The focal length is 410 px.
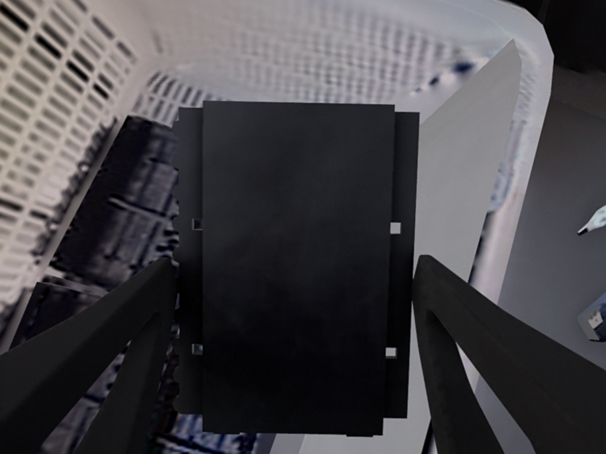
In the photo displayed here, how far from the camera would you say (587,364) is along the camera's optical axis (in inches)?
2.50

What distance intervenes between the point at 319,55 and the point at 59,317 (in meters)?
0.241

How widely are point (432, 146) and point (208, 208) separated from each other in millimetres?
196

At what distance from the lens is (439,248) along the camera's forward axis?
215 millimetres

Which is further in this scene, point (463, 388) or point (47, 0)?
point (47, 0)

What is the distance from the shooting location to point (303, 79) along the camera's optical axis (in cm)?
28.5

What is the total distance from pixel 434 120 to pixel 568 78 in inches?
5.34

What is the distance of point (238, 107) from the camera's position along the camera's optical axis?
0.107 m

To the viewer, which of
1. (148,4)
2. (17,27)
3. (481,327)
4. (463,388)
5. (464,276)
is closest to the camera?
(481,327)

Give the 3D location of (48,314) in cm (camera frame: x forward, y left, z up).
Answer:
(27.2, 16.8, -5.8)

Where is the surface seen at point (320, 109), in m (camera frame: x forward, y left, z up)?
(0.107, -0.005, 0.031)

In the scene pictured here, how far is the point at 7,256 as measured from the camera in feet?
0.841

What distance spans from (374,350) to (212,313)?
0.149 feet

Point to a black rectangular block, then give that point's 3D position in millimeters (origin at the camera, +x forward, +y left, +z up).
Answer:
[315, 330], at (112, -3, -28)

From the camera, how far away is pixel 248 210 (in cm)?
10.9

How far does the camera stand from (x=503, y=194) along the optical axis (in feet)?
0.632

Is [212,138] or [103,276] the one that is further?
[103,276]

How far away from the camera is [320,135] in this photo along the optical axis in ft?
0.353
